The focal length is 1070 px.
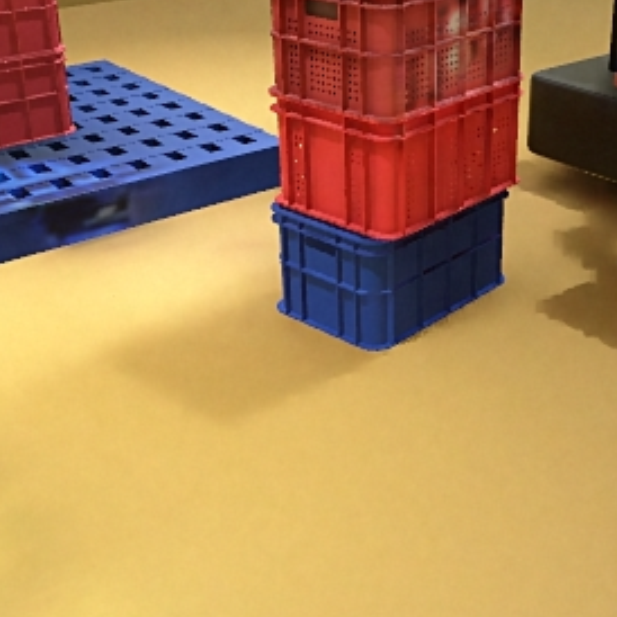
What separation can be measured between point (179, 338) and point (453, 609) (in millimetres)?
985

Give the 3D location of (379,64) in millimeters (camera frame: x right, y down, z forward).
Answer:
(135, -467, 2012)

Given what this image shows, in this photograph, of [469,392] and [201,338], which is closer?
[469,392]

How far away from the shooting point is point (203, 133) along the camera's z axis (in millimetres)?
3213

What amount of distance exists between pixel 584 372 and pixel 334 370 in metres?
0.511

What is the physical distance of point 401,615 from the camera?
159.5 cm

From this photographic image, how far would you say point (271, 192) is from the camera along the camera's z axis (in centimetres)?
311.6

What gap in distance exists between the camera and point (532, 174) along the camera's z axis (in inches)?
124.88

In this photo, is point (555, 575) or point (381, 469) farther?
point (381, 469)

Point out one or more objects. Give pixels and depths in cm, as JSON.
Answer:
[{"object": "red plastic crate", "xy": [386, 46], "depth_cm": 199.2}, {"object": "stacked red crate", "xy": [446, 151], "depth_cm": 221.5}]

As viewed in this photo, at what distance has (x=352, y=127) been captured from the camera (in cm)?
212.8

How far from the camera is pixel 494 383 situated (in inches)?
84.20

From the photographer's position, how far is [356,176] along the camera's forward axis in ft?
7.120

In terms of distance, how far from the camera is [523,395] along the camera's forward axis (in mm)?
2097

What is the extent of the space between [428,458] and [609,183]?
1477 millimetres

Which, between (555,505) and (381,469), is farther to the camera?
(381,469)

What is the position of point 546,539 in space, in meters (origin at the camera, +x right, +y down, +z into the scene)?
(0.382, 0.369, 1.721)

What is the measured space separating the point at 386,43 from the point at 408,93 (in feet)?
0.400
